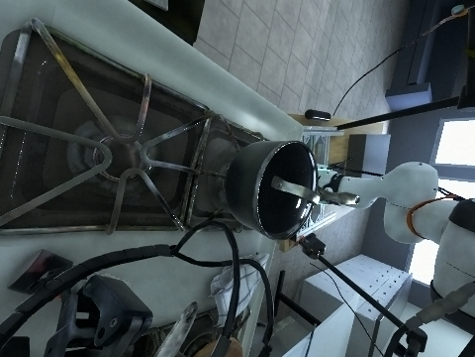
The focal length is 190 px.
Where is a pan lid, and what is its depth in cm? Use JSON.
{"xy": [285, 216], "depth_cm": 29.7}
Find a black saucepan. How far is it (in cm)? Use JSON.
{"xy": [238, 189], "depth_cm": 28.3}
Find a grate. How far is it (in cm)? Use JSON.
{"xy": [19, 59], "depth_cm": 18.4}
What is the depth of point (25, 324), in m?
0.220
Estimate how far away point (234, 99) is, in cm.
35.5
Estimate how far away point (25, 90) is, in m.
0.192
